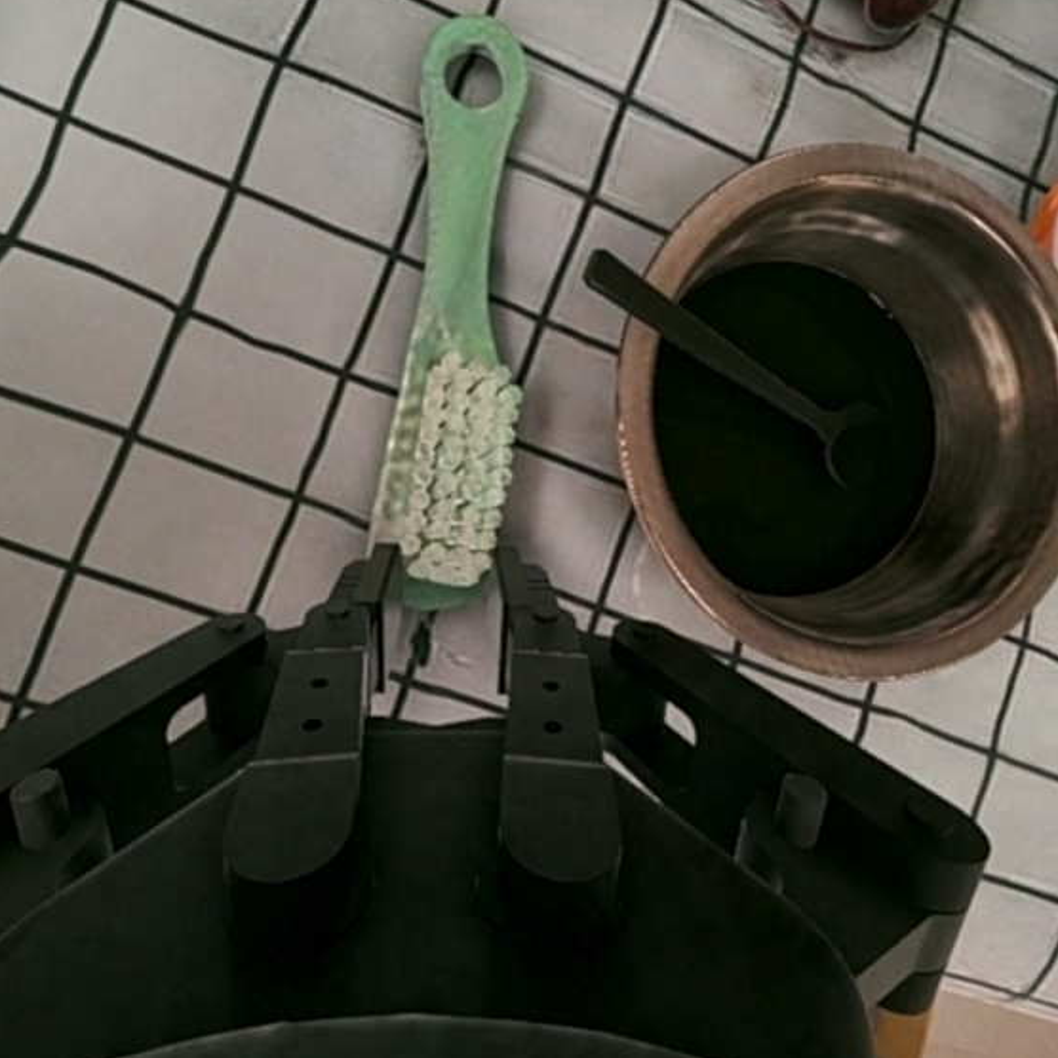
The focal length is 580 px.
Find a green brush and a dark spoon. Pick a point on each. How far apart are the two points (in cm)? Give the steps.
Green brush: at (450, 370), depth ≈ 14.8 cm
Dark spoon: at (630, 297), depth ≈ 12.7 cm
Difference across the image ≈ 4.2 cm
Depth difference = 14.8 - 12.7 = 2.1 cm
Straight-line distance = √(difference across the image² + depth difference²) = √(4.2² + 2.1²) = 4.7 cm
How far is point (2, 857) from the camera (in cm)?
6.9
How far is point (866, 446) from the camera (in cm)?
18.2
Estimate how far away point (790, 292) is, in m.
0.179
